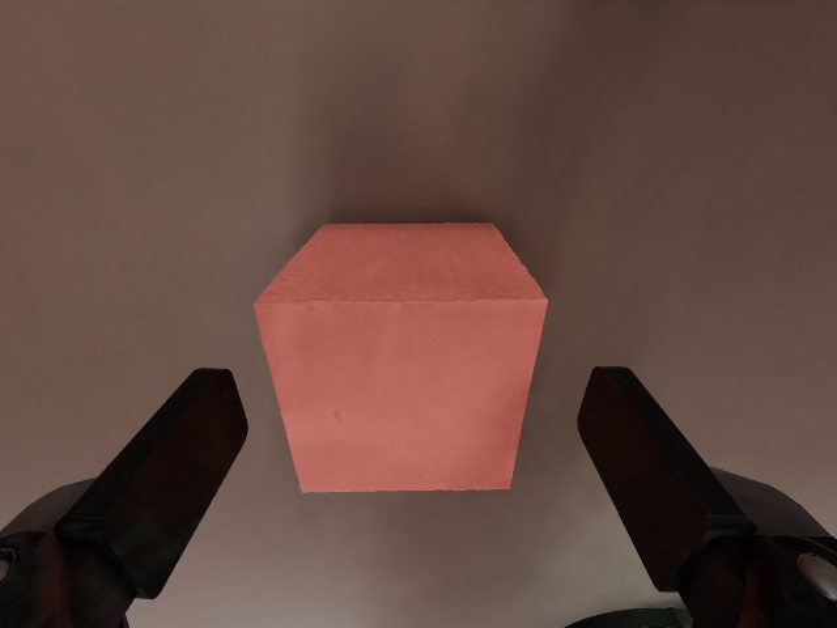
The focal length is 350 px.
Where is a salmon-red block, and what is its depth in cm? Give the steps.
Pixel: (391, 397)
Edge pixels: (266, 359), (537, 354)
Apparent size = √((537 − 266)² + (359 − 354)²) = 271 px
Real size ≈ 6.0 cm
Distance = focal length × real size ÷ apparent size = 350 × 6.0 ÷ 271 = 7.7 cm
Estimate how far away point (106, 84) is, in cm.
10.1
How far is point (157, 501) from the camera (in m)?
0.060
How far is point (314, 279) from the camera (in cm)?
8.0
